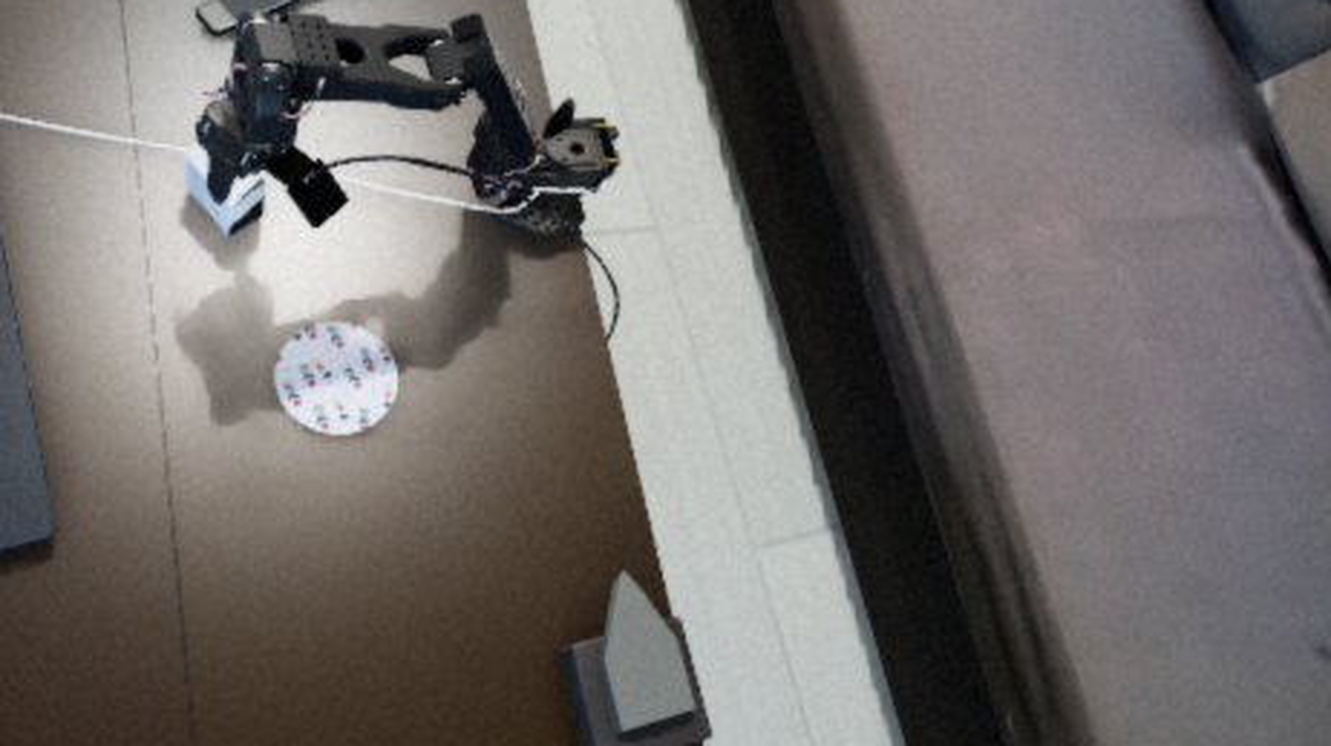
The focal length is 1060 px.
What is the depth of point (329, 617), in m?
0.822
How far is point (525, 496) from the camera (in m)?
0.915
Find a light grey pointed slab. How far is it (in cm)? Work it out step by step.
Position in the image: (643, 666)
Edge pixels: (617, 576), (656, 719)
Size in pixels = √((656 - 617)² + (719 - 576)²) = 148 px
Physical size ≈ 11.5 cm
Depth = focal length × physical size / size in pixels = 1060 × 11.5 / 148 = 82.4 cm
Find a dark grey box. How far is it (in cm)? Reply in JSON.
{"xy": [597, 712], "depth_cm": 82.9}
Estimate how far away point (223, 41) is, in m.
0.971
